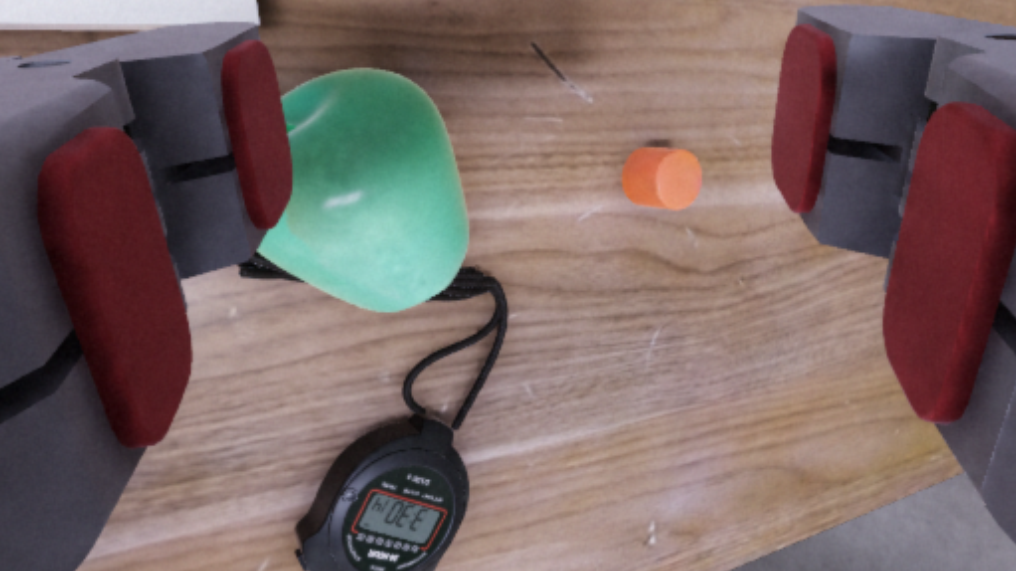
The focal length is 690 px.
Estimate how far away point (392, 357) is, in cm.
27.4
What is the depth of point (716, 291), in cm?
35.7
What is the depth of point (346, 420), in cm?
26.9
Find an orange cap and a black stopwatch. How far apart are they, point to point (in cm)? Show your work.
Orange cap: pixel (665, 184), depth ≈ 29.6 cm
Black stopwatch: pixel (374, 506), depth ≈ 25.9 cm
Difference in the image plane ≈ 17.1 cm
Depth difference = 29.6 − 25.9 = 3.7 cm
Total distance = √(difference in the image plane² + depth difference²) = √(17.1² + 3.7²) = 17.5 cm
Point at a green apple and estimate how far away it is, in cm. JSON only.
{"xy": [366, 180], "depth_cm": 18.6}
